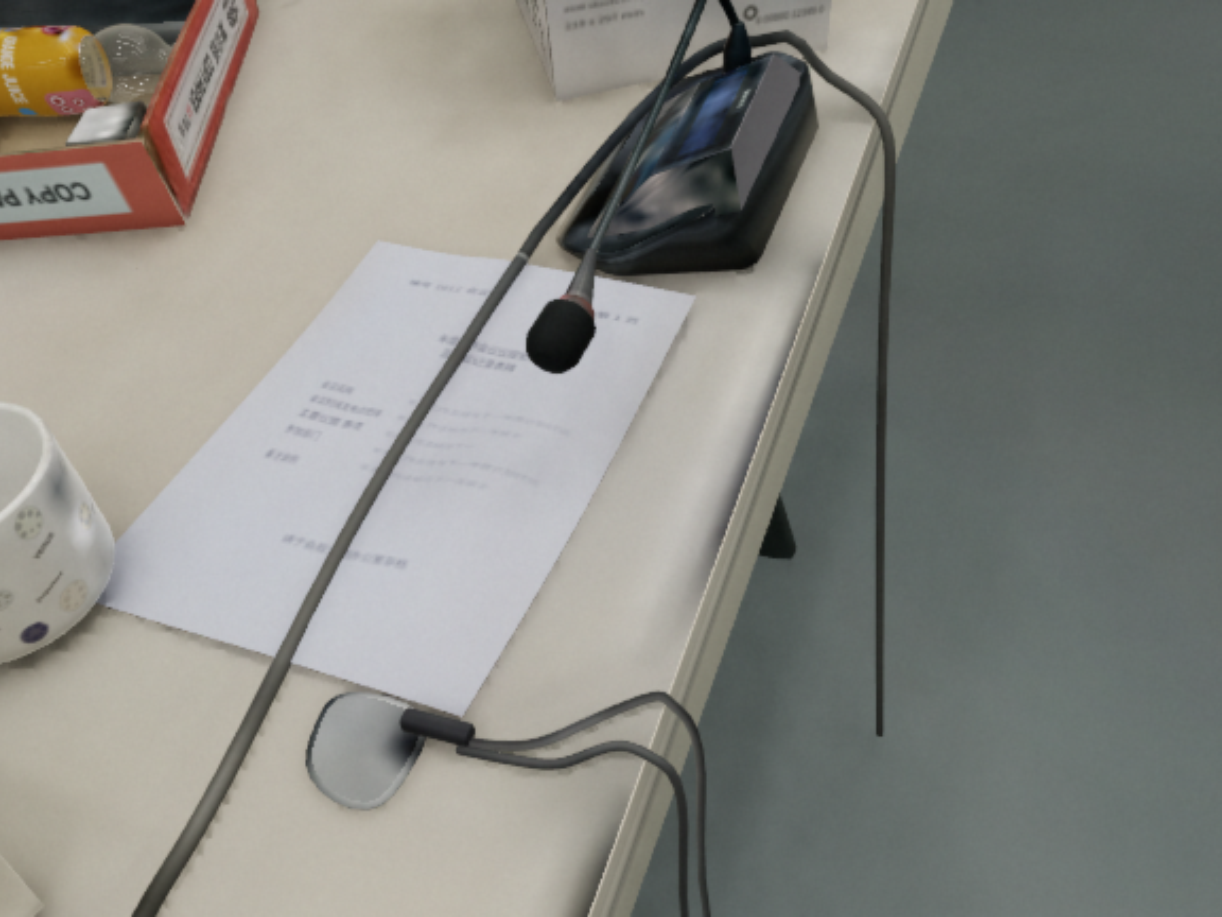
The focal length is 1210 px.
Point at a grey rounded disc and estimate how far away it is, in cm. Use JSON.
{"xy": [365, 773], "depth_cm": 50.5}
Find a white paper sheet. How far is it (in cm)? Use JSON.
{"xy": [440, 584], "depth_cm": 56.7}
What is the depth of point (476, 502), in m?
0.599
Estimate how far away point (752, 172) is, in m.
0.727
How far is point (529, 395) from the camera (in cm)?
65.9
